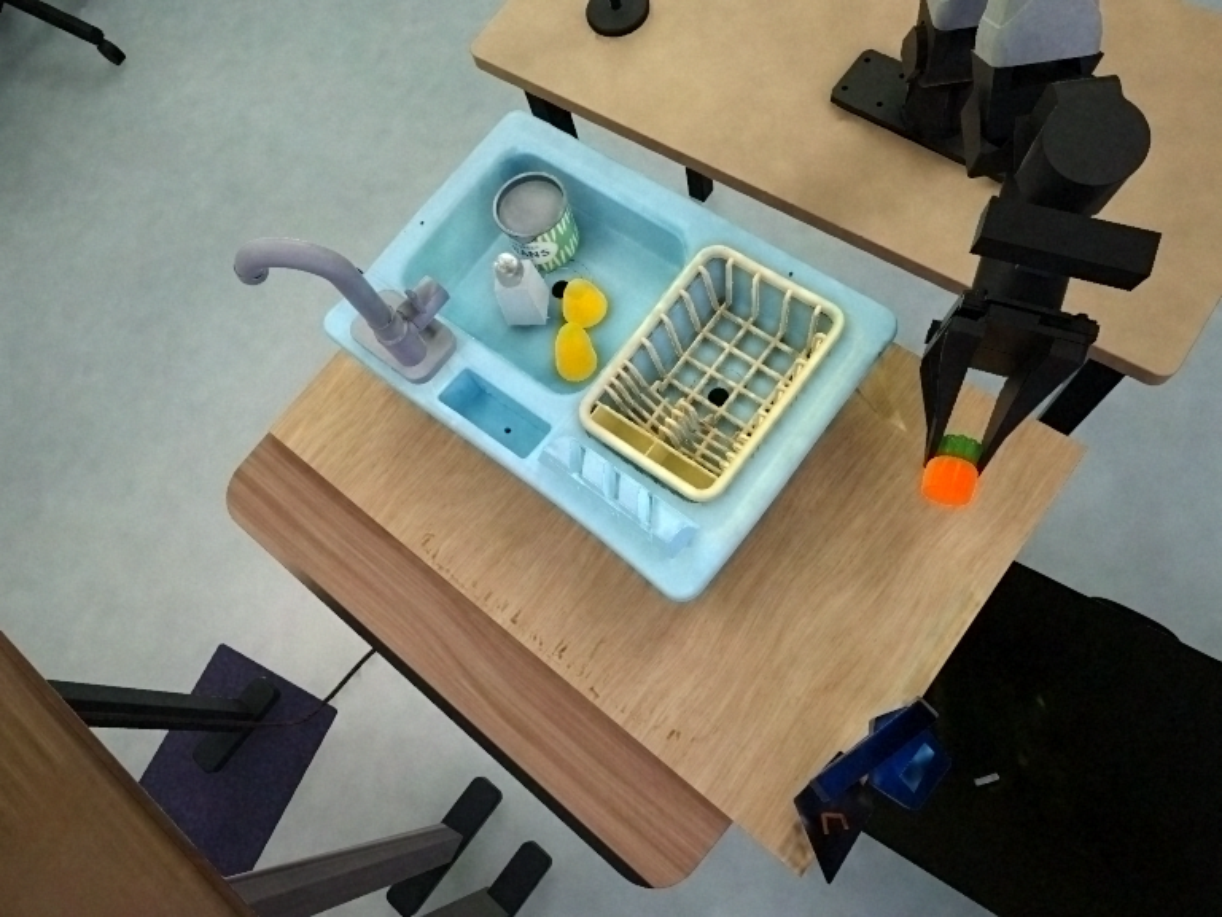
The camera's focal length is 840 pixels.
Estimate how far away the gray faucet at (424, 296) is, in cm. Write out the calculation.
Real span ≈ 3.6 cm
Opposite edges: (407, 318), (437, 282)
Span in the image = √((437 − 407)² + (318 − 282)²) = 47 px
Depth = focal length × real span ÷ span in the image = 840 × 3.6 ÷ 47 = 64.3 cm
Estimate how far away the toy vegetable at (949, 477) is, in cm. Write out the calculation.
Real span ≈ 5.0 cm
Opposite edges: (943, 504), (961, 434)
Span in the image = √((961 − 943)² + (504 − 434)²) = 72 px
Depth = focal length × real span ÷ span in the image = 840 × 5.0 ÷ 72 = 58.3 cm
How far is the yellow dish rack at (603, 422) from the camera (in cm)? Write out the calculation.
Real span ≈ 18.5 cm
Opposite edges: (638, 466), (781, 275)
Span in the image = √((781 − 638)² + (466 − 275)²) = 239 px
Depth = focal length × real span ÷ span in the image = 840 × 18.5 ÷ 239 = 65.0 cm
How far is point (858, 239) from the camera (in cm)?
80.8
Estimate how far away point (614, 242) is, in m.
0.755
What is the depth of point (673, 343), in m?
0.682
